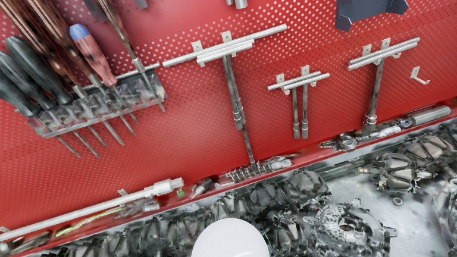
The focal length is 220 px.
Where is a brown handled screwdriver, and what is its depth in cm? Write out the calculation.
Pixel: (43, 42)
Edge pixels: (39, 54), (52, 43)
Span in the image = √((52 - 39)² + (54 - 43)²) = 17 px
Actual span ≈ 1.9 cm
Depth = focal length × actual span / span in the image = 220 × 1.9 / 17 = 24.6 cm
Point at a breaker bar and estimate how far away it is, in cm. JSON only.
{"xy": [166, 186], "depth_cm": 43.9}
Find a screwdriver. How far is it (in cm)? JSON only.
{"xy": [89, 44], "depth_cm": 25.5}
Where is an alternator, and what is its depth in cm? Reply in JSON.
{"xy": [353, 245], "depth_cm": 36.3}
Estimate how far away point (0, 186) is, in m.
0.39
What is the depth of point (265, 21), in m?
0.31
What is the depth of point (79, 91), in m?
0.29
